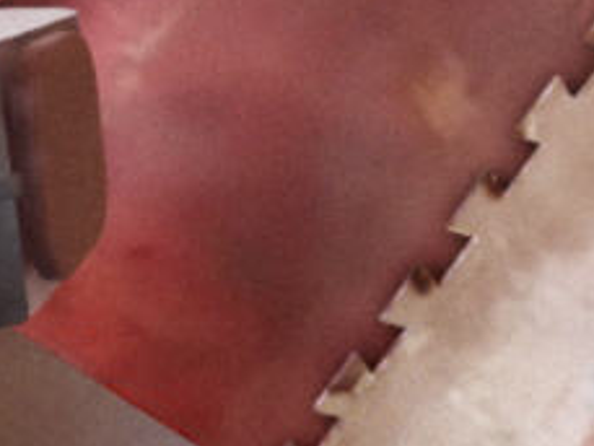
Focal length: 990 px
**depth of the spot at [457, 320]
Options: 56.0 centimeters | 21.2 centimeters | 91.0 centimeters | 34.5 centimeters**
56.0 centimeters

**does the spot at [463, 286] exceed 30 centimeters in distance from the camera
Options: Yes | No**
Yes

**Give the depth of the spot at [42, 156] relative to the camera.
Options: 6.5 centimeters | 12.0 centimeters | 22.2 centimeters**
12.0 centimeters

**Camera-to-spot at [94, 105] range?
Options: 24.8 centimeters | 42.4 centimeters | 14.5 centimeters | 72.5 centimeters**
14.5 centimeters

